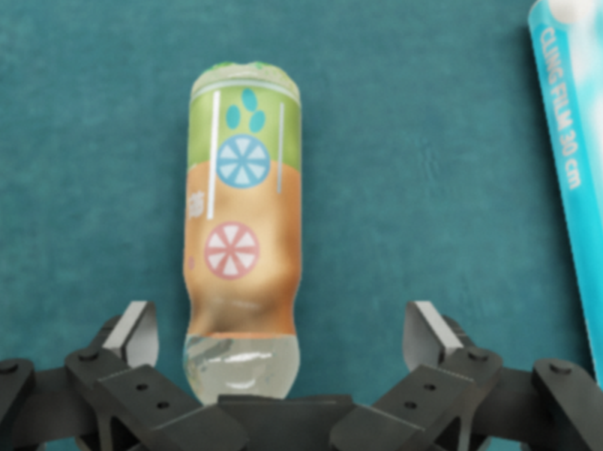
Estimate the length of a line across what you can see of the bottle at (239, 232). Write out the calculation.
Physical size ≈ 5.9 cm
Edge pixels: (184, 232), (301, 232)
Apparent size = 301 - 184 = 117 px
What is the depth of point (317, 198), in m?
0.318
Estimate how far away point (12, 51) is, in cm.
34.2
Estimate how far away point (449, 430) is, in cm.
11.9
